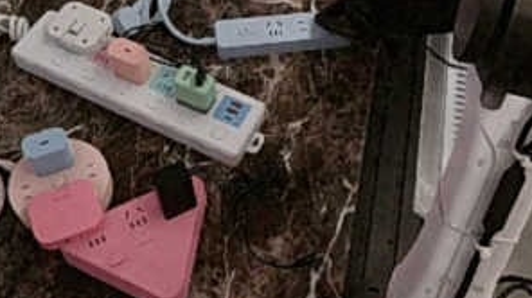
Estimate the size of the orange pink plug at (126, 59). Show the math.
Actual size ≈ 5.2 cm
Opposite edges: (107, 52), (150, 69)
Apparent size = √((150 − 107)² + (69 − 52)²) = 46 px
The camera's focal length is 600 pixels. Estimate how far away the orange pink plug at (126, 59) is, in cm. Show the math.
Depth = focal length × actual size / apparent size = 600 × 5.2 / 46 = 67.8 cm
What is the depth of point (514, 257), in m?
0.62
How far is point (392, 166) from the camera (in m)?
0.68
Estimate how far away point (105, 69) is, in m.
0.69
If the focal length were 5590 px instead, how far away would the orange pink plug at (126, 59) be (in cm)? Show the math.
Depth = focal length × actual size / apparent size = 5590 × 5.2 / 46 = 631.9 cm
